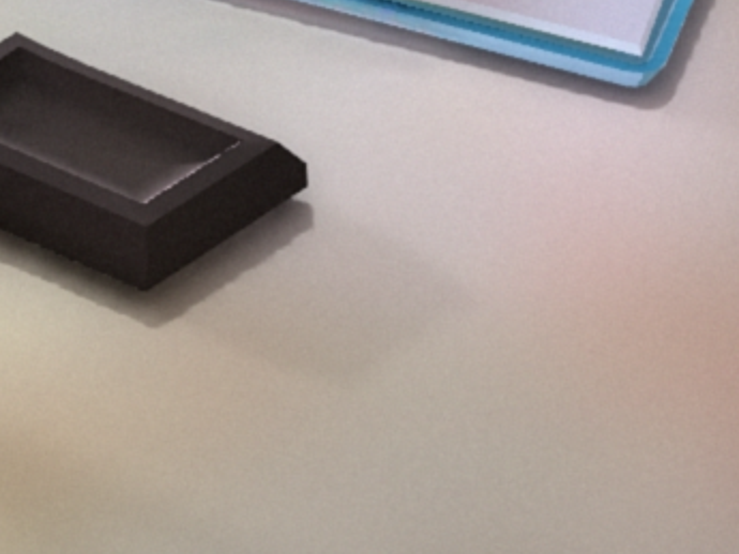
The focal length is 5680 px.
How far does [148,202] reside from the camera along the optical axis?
221.9 cm

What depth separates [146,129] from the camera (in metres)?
2.266

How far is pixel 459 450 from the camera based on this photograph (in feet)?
7.133

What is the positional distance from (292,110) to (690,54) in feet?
0.577

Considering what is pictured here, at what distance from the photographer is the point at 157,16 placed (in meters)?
2.361

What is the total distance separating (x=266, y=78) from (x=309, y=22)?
43 millimetres

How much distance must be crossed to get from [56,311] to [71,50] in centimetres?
16.4

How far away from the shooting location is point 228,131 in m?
2.258

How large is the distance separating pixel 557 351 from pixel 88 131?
0.209 metres

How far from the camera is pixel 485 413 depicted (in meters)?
2.191

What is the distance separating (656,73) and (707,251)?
11.4 cm

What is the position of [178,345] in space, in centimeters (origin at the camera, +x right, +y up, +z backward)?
(-7.4, -2.7, -220.5)

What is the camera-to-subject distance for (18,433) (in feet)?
7.079

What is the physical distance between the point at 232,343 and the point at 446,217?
0.121 meters

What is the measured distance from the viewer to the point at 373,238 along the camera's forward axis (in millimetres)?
2265

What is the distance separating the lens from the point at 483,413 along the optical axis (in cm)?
219.1

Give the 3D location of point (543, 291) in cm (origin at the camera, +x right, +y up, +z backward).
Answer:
(6.9, -0.6, -225.0)

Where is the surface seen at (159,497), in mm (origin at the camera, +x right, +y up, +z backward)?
(-79, -83, -2138)
